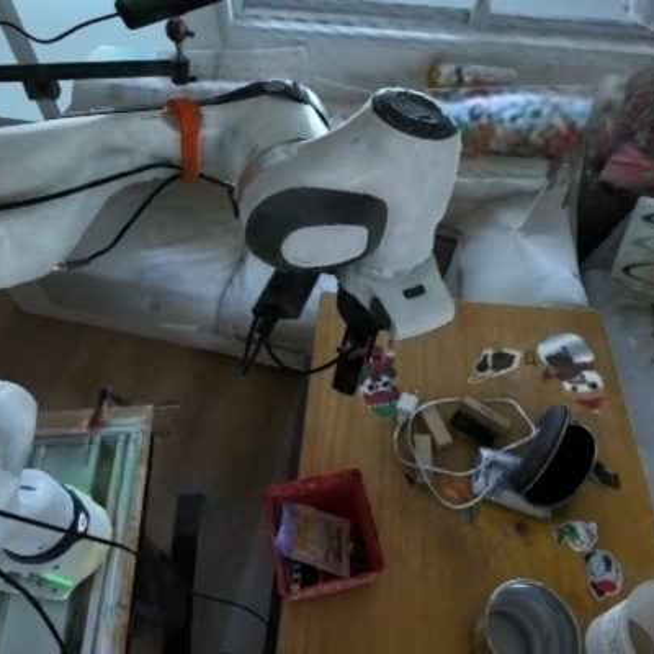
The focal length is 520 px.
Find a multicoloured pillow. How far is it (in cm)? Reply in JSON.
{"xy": [486, 126], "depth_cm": 168.4}
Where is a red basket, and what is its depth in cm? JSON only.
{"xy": [335, 496], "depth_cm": 74.7}
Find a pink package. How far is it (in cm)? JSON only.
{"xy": [625, 164], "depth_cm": 176.4}
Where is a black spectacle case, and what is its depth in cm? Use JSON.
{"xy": [559, 476], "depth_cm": 74.9}
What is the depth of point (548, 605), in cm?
58.4
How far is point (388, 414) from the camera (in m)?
0.836
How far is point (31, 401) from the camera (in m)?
0.718
